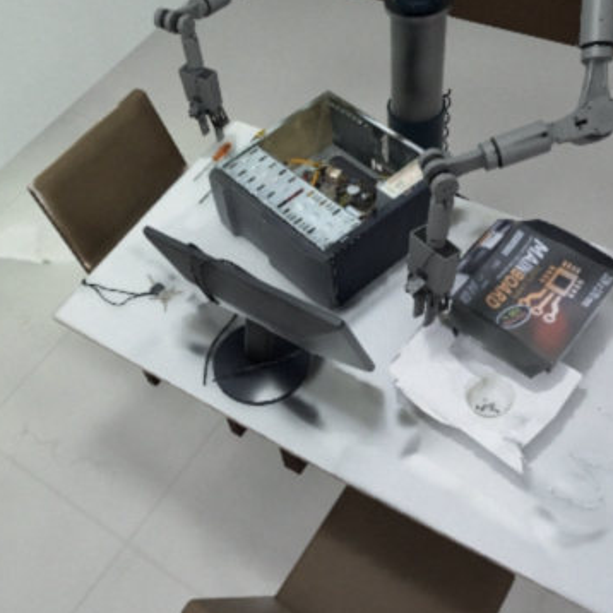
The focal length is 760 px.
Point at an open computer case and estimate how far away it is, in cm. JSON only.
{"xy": [363, 247], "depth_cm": 166.7}
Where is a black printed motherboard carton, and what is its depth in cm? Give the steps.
Location: (512, 293)
Opposite edges: (468, 250), (585, 328)
Apparent span = √((585 − 468)² + (328 − 250)²) = 141 px
Actual span ≈ 29.1 cm
Depth = focal length × actual span ÷ apparent span = 760 × 29.1 ÷ 141 = 156.9 cm
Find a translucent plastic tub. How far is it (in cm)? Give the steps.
Location: (502, 398)
Opposite edges: (464, 395), (515, 395)
Apparent span = 515 − 464 = 51 px
Actual span ≈ 9.5 cm
Depth = focal length × actual span ÷ apparent span = 760 × 9.5 ÷ 51 = 141.6 cm
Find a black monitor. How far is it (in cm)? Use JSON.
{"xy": [244, 368], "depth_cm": 167.6}
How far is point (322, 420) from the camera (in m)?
1.595
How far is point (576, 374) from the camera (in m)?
1.506
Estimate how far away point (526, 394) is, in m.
1.505
